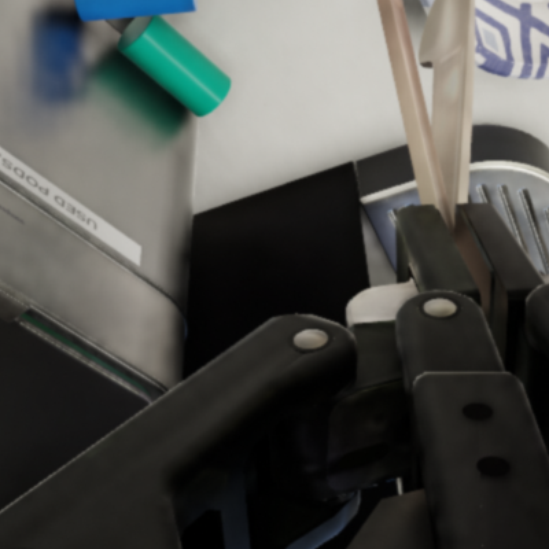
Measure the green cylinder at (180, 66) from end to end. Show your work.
True size ≈ 6.6 cm
Opposite edges: (129, 23), (222, 102)
Size in pixels = √((222 − 129)² + (102 − 23)²) = 122 px
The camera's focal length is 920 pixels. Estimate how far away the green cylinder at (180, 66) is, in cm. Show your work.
Distance from the camera = focal length × true size / size in pixels = 920 × 6.6 / 122 = 49.8 cm
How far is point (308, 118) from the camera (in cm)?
55.9
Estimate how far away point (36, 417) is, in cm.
38.0
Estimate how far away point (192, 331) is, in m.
0.525
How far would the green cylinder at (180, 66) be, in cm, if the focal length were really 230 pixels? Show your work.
Distance from the camera = focal length × true size / size in pixels = 230 × 6.6 / 122 = 12.4 cm
